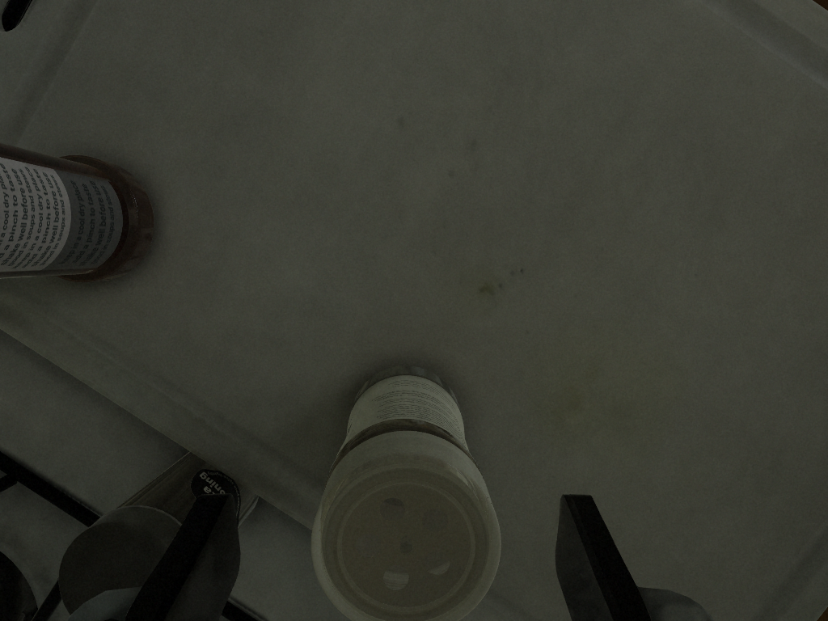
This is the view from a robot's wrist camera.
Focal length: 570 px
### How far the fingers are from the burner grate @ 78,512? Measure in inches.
About 9.0 inches from the burner grate @ 78,512.

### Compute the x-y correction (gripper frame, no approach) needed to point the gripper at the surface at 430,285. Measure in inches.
The sideways and vertical offset from the gripper's axis to the surface at 430,285 is 0.4 inches right and 1.0 inches up.

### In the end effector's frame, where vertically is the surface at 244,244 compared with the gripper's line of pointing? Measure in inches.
I'd say 1.7 inches up.

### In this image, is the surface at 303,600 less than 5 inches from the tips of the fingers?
No.

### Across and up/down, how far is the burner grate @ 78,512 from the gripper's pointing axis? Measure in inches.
It's 6.5 inches left and 3.9 inches down in the gripper's frame.

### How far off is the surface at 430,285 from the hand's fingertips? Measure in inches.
roughly 4.2 inches

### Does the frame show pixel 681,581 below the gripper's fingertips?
Yes.

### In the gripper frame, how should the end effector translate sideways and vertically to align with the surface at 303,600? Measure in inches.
The in-plane displacement from the gripper axis to the surface at 303,600 amounts to 2.1 inches left and 5.6 inches down.

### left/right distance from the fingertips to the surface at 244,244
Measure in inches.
Maybe 2.6 inches left.

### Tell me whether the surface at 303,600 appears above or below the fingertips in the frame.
The surface at 303,600 appears below the fingertips in the frame.

